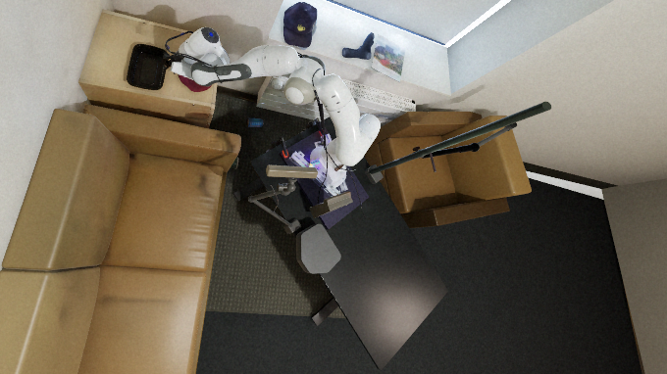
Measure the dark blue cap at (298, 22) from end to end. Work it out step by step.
Real span ≈ 25.5 cm
Opposite edges: (294, 45), (303, 2)
Apparent span = √((303 − 294)² + (45 − 2)²) = 44 px
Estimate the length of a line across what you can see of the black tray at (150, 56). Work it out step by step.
Real span ≈ 20.9 cm
Opposite edges: (143, 88), (151, 46)
Apparent span = √((151 − 143)² + (88 − 46)²) = 43 px
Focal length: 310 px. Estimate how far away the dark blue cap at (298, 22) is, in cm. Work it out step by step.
Depth = focal length × real span / apparent span = 310 × 25.5 / 44 = 179.7 cm
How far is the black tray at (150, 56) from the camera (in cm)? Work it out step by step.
Depth = focal length × real span / apparent span = 310 × 20.9 / 43 = 150.7 cm
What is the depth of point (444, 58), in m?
2.176
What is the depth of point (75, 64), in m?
1.252
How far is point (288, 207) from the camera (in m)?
1.511
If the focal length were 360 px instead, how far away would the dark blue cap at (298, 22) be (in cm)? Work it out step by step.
Depth = focal length × real span / apparent span = 360 × 25.5 / 44 = 208.6 cm
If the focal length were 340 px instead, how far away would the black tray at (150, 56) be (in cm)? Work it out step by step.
Depth = focal length × real span / apparent span = 340 × 20.9 / 43 = 165.3 cm
